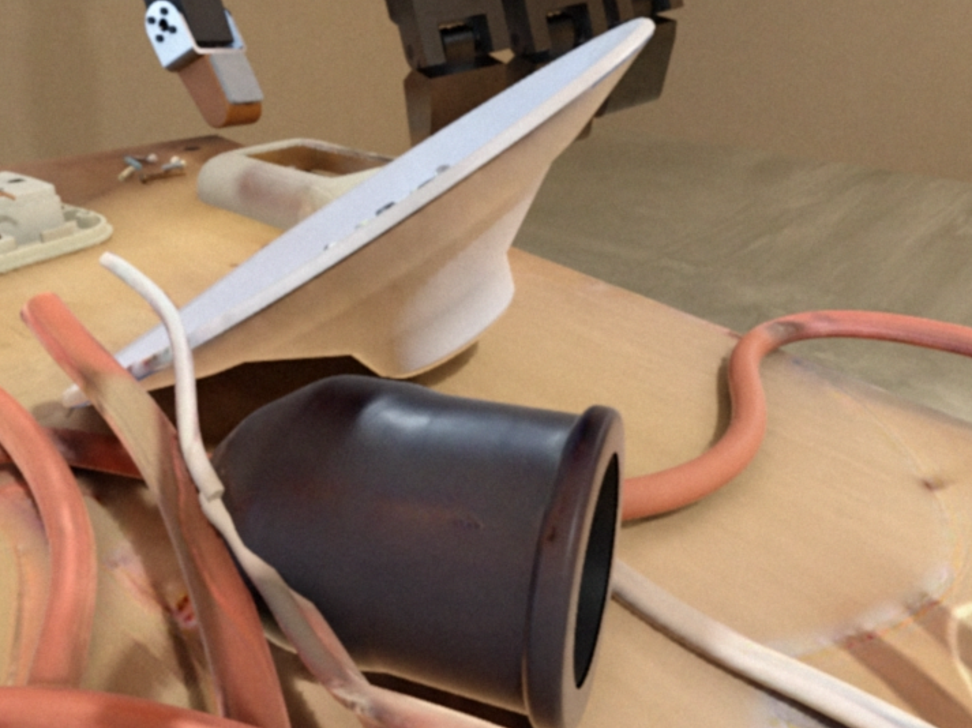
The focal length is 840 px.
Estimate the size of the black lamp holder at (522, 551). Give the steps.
Actual size ≈ 5.5 cm
Opposite edges: (234, 530), (613, 575)
Size in pixels = √((613 − 234)² + (575 − 530)²) = 382 px
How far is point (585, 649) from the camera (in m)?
0.116
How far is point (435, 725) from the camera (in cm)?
7.2
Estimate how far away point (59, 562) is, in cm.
13.5
